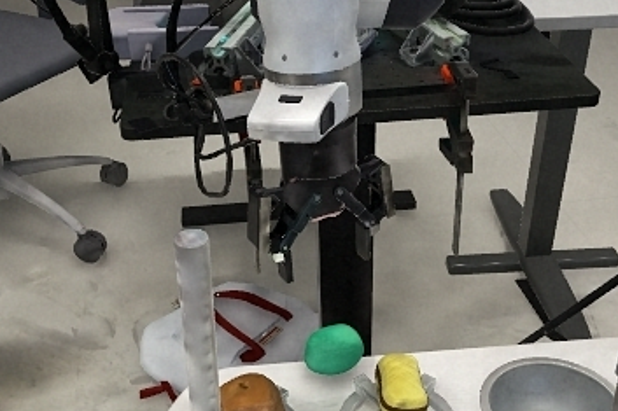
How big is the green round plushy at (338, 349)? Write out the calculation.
Physical size ≈ 6.9 cm
Opposite edges: (304, 349), (363, 349)
Size in the image = 363 - 304 = 59 px
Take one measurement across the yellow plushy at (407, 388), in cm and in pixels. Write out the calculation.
Physical size ≈ 4.9 cm
Opposite edges: (378, 392), (423, 386)
Size in the image = sqrt((423 - 378)^2 + (392 - 386)^2) = 45 px
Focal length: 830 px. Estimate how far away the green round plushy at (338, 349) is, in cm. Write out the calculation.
Depth = focal length * physical size / size in the image = 830 * 6.9 / 59 = 97.1 cm
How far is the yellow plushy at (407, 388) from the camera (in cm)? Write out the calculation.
Depth = focal length * physical size / size in the image = 830 * 4.9 / 45 = 90.4 cm
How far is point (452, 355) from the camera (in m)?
1.021
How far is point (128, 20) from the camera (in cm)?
121.1
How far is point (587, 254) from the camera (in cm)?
193.0
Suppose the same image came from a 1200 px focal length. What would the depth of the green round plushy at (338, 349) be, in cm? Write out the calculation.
Depth = focal length * physical size / size in the image = 1200 * 6.9 / 59 = 140.3 cm
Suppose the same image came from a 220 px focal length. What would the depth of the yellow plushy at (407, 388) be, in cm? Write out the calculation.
Depth = focal length * physical size / size in the image = 220 * 4.9 / 45 = 24.0 cm
